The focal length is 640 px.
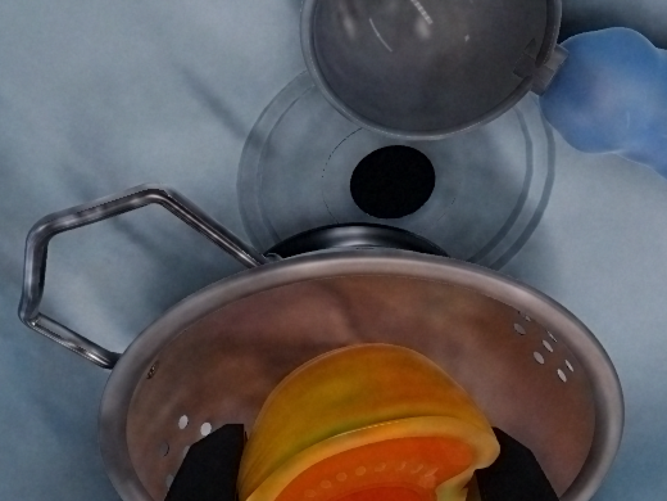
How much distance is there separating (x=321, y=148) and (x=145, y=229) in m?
0.042

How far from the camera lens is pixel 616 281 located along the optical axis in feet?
0.493

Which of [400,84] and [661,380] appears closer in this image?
[400,84]

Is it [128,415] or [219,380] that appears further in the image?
[219,380]

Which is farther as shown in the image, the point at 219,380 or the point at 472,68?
the point at 219,380

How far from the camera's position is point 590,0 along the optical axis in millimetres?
113

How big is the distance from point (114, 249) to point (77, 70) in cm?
4.1

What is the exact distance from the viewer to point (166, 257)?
0.144 meters

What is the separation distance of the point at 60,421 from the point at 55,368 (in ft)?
0.042

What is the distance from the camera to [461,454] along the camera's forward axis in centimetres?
11.0

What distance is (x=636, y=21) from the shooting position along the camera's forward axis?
11.5cm

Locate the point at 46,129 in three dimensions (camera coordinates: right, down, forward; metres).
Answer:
(-0.056, -0.024, 0.126)

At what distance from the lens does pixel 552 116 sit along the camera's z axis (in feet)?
0.338

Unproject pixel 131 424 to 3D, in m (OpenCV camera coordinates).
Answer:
(-0.039, 0.033, 0.123)

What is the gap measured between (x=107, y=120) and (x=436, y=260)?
7.1cm

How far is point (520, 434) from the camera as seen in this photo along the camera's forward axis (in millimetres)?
146

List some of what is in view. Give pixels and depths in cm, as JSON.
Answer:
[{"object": "orange fruit", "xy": [361, 466], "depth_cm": 10.6}]

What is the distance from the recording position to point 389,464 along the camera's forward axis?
0.352 feet
